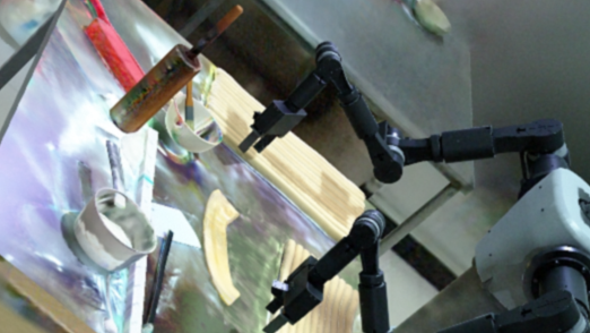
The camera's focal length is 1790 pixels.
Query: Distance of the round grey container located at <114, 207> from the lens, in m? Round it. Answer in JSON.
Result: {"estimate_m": 3.7}
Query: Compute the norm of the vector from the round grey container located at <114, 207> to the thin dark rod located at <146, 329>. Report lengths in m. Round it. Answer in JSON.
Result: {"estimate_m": 0.3}
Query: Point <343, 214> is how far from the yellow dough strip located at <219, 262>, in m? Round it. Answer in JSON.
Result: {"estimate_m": 0.7}
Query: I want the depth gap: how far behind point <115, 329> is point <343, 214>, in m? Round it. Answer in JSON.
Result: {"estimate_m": 1.1}
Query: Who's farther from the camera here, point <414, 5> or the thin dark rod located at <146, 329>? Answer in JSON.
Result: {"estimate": "point <414, 5>"}
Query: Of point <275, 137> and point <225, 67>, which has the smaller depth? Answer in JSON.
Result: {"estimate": "point <275, 137>"}
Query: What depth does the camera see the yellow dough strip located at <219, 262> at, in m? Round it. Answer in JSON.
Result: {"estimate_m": 4.0}
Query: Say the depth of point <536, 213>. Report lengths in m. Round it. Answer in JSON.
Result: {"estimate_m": 4.1}
